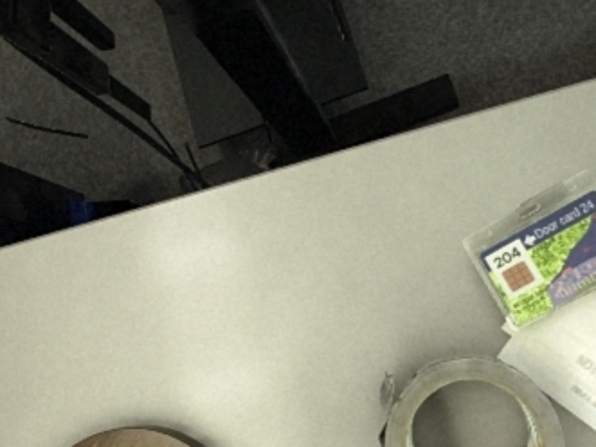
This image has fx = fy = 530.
Input: Pixel (63, 166) is how far from the camera in cm? No need to be exact.
Output: About 136 centimetres from the camera.
Input: hey which is further back, pixel (121, 231) or pixel (325, 440)
Output: I think pixel (121, 231).
Input: How far from the camera would you say pixel (586, 94) is in cm? No need to be exact.
Output: Somewhere near 35 centimetres.
